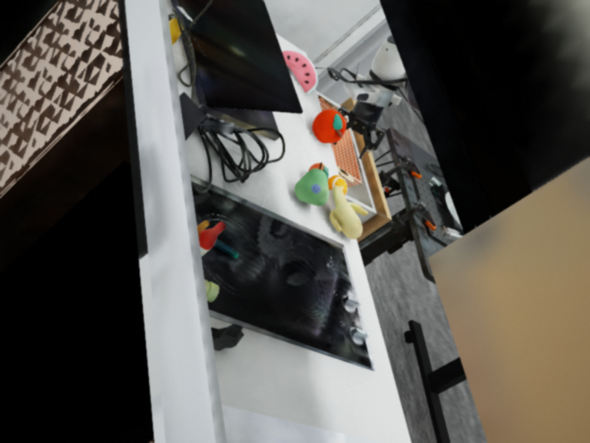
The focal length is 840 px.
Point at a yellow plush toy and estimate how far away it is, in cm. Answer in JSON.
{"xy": [346, 222], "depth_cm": 189.7}
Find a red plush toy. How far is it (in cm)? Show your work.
Pixel: (332, 130)
Edge pixels: (317, 114), (341, 138)
Apparent size = sqrt((341 - 317)^2 + (138 - 114)^2) = 34 px
True size ≈ 8.3 cm
Distance from the camera = focal length * true size / apparent size = 840 * 8.3 / 34 = 205.1 cm
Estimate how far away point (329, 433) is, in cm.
150.5
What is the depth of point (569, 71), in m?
0.938
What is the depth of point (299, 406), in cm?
148.3
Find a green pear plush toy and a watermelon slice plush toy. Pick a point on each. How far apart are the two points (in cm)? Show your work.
Green pear plush toy: pixel (319, 190), depth ≈ 183.4 cm
Watermelon slice plush toy: pixel (298, 59), depth ≈ 218.2 cm
Difference in the image plane ≈ 35.4 cm
Depth difference = 218.2 - 183.4 = 34.8 cm
Straight-line distance = sqrt(difference in the image plane^2 + depth difference^2) = sqrt(35.4^2 + 34.8^2) = 49.6 cm
